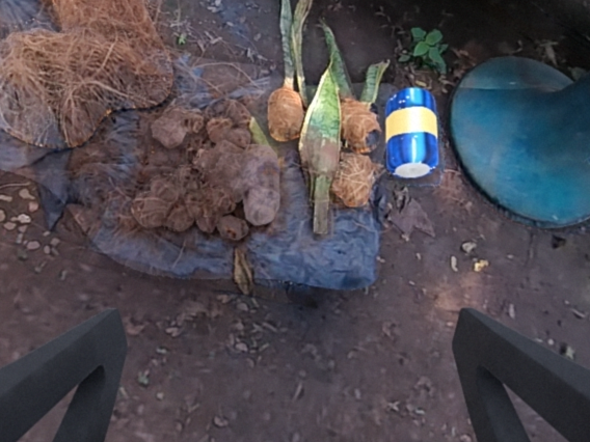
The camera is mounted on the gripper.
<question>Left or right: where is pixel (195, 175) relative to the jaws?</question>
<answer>Hmm, left.</answer>
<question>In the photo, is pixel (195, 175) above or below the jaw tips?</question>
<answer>In the photo, pixel (195, 175) is above the jaw tips.</answer>
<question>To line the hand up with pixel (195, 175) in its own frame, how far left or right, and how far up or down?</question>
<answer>The sideways and vertical offset from the gripper's axis to pixel (195, 175) is 0.104 m to the left and 0.114 m down.</answer>
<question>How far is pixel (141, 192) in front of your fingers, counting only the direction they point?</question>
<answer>Still 0.371 m.</answer>
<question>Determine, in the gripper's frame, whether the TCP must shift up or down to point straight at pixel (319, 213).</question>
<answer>In the gripper frame, the vertical direction toward pixel (319, 213) is down.</answer>
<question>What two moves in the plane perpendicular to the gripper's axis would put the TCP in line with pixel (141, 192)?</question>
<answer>You'd move 0.167 m to the left and 0.131 m down.</answer>
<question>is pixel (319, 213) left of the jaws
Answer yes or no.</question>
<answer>No.</answer>
